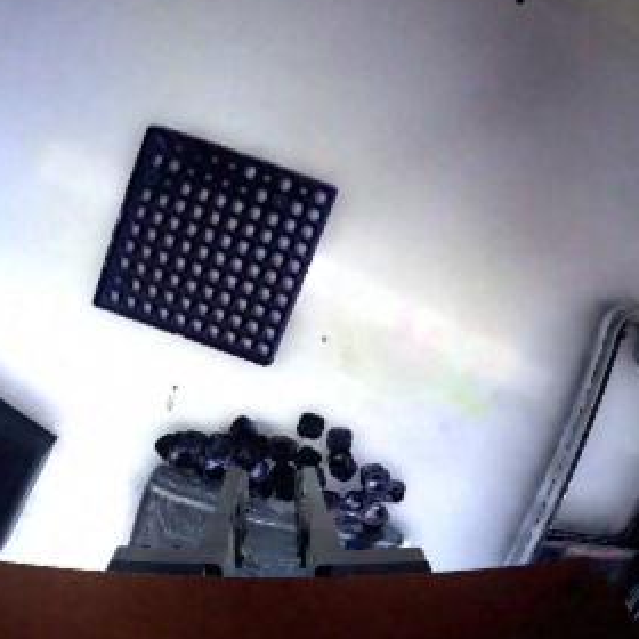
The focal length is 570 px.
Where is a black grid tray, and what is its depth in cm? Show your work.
Pixel: (165, 261)
Opposite edges: (118, 212), (305, 277)
Span in pixels = sqrt((305 - 118)**2 + (277 - 212)**2) = 198 px
Actual span ~ 8.1 cm
Distance = focal length * actual span / span in pixels = 570 * 8.1 / 198 = 23.3 cm
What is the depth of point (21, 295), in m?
0.23
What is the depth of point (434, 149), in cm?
21.4
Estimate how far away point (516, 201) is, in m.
0.22
